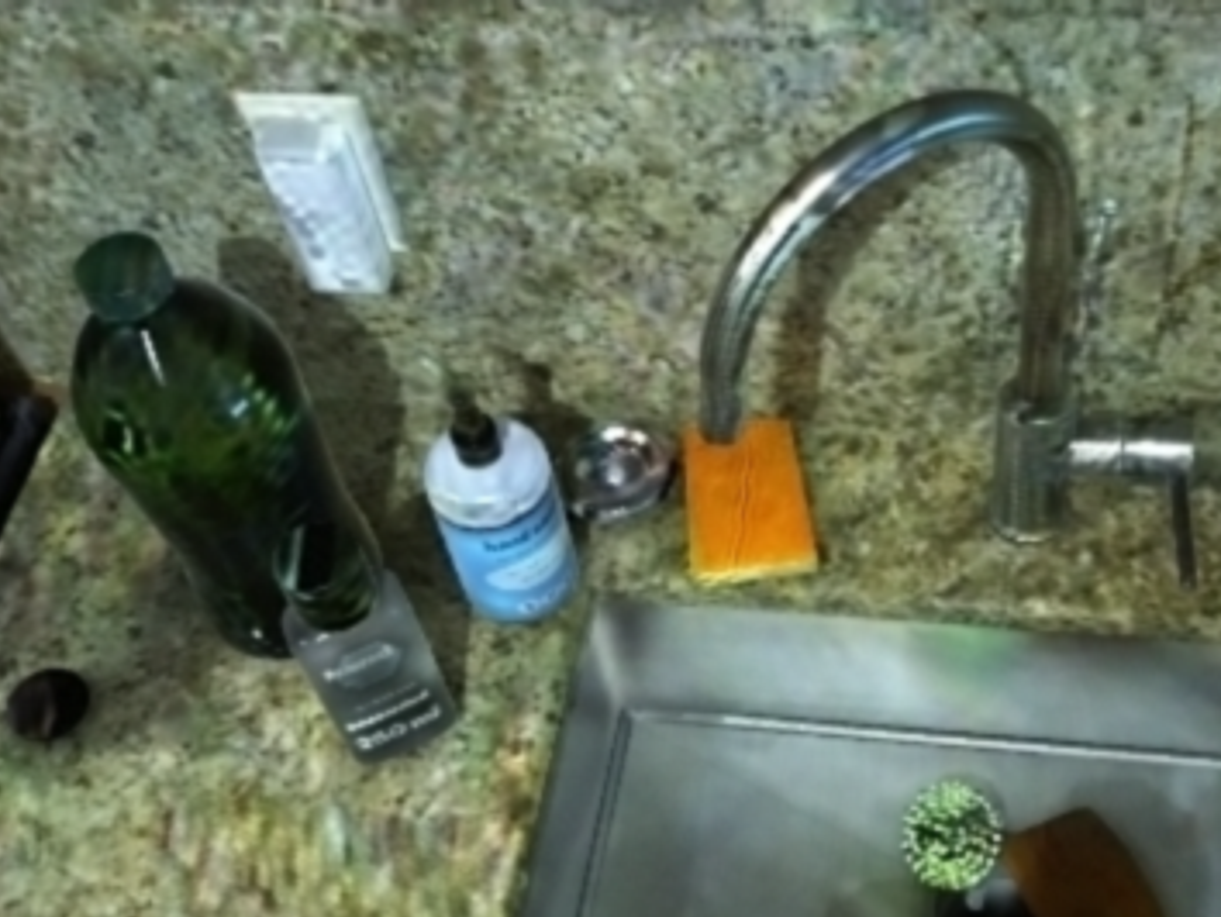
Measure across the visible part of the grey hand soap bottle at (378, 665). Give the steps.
Real size: about 6.2 cm
Opposite edges: (317, 693), (427, 644)
Size in the image = sqrt((427 - 317)^2 + (693 - 644)^2) = 120 px
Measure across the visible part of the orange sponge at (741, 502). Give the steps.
Real size: about 7.3 cm
Opposite edges: (686, 506), (806, 498)
Size in the image = sqrt((806 - 686)^2 + (506 - 498)^2) = 120 px
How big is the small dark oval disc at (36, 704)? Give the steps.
Real size: about 5.0 cm
Opposite edges: (6, 704), (88, 704)
Size in the image = 88 - 6 = 82 px
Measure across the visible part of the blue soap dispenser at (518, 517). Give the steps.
Real size: about 6.7 cm
Opposite edges: (445, 540), (561, 505)
Size in the image = sqrt((561 - 445)^2 + (540 - 505)^2) = 121 px
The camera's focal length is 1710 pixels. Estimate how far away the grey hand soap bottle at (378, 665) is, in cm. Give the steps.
Distance from the camera = focal length * real size / size in the image = 1710 * 6.2 / 120 = 88.3 cm
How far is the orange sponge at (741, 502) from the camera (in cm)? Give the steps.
Distance from the camera = focal length * real size / size in the image = 1710 * 7.3 / 120 = 104.0 cm
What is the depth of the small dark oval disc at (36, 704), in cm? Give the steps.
Distance from the camera = focal length * real size / size in the image = 1710 * 5.0 / 82 = 104.3 cm
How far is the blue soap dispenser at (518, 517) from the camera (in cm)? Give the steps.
Distance from the camera = focal length * real size / size in the image = 1710 * 6.7 / 121 = 94.7 cm
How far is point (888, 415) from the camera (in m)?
1.058
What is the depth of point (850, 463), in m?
1.062
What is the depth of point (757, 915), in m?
1.069
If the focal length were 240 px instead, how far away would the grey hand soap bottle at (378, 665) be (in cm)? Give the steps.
Distance from the camera = focal length * real size / size in the image = 240 * 6.2 / 120 = 12.4 cm
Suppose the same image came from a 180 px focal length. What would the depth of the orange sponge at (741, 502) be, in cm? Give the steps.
Distance from the camera = focal length * real size / size in the image = 180 * 7.3 / 120 = 10.9 cm
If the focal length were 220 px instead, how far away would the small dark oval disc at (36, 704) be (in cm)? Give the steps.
Distance from the camera = focal length * real size / size in the image = 220 * 5.0 / 82 = 13.4 cm
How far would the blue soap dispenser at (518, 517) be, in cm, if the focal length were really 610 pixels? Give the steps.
Distance from the camera = focal length * real size / size in the image = 610 * 6.7 / 121 = 33.8 cm
